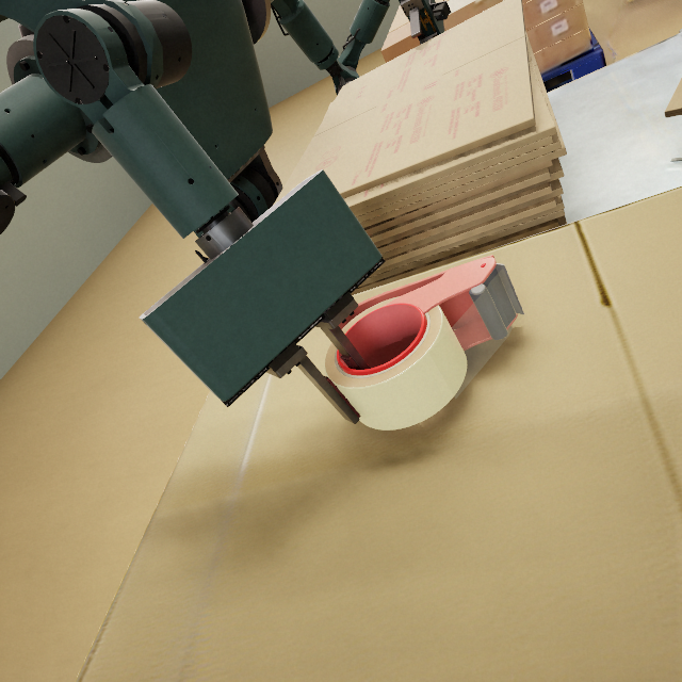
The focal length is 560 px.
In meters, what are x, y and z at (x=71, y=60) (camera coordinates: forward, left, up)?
(0.322, 0.156, 0.162)

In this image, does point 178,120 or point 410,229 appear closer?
point 178,120

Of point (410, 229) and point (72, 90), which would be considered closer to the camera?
point (72, 90)

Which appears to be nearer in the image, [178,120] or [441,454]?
[178,120]

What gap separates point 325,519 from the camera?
0.396 meters

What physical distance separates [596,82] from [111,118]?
1027mm

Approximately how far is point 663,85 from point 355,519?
0.930m

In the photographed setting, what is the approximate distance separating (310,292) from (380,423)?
0.364ft

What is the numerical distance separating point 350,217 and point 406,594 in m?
0.241

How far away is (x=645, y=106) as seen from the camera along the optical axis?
35.58 inches

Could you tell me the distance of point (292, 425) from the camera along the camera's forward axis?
0.493 m

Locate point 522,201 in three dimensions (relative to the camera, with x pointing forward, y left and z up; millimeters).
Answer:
(647, -212, 162)

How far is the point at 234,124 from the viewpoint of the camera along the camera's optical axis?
0.884 metres

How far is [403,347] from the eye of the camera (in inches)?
18.28

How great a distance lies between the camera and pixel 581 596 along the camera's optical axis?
281mm

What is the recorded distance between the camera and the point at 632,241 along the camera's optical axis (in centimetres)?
46.3

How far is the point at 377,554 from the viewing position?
1.165 feet
